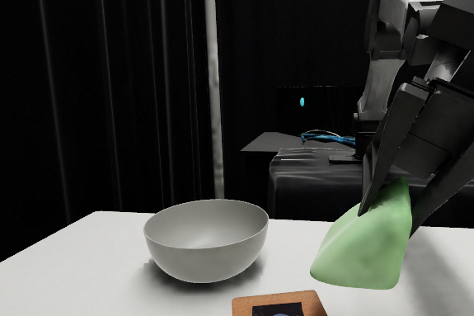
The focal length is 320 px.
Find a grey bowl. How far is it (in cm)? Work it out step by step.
Location: (230, 246)
Opposite edges: (145, 241), (265, 241)
Size in the image = 265 - 145 = 120 px
Physical size ~ 14.9 cm
Distance = focal length * physical size / size in the image = 320 * 14.9 / 120 = 39.7 cm
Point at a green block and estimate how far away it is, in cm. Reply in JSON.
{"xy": [372, 250], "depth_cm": 24.2}
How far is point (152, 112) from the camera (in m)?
1.284
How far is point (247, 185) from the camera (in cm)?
160.2
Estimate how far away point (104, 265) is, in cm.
46.5
